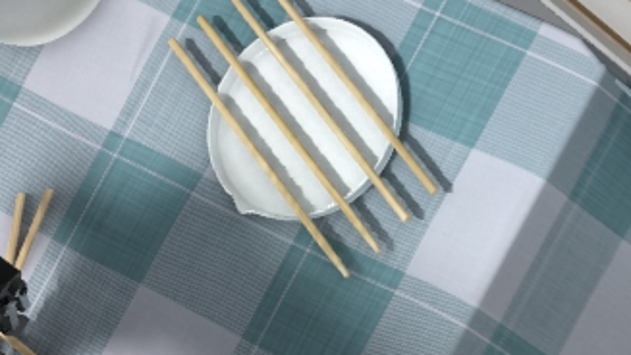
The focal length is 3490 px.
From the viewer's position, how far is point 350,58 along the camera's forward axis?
2001 millimetres

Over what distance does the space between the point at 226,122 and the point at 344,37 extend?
3.38 inches

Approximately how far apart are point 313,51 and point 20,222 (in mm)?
207

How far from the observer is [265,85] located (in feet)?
6.633

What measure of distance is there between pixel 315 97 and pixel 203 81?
76 mm

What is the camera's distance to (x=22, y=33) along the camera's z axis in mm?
2084

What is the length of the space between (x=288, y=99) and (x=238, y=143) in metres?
0.039

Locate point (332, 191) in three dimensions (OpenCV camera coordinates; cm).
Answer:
(1.0, 0.8, 196.1)

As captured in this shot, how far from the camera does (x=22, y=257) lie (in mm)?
2060

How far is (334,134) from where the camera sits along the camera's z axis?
199.0 centimetres

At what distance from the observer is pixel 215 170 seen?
2.008m

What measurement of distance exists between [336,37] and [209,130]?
0.300 feet

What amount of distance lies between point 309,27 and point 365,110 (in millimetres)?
68

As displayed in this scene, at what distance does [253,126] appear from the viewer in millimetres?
2016

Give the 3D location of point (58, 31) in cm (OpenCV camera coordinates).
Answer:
(-15.4, -8.7, 209.3)

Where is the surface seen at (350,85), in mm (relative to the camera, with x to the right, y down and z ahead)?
(20, -52, 1978)

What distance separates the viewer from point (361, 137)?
198.1cm

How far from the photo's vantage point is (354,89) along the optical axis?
6.484 feet
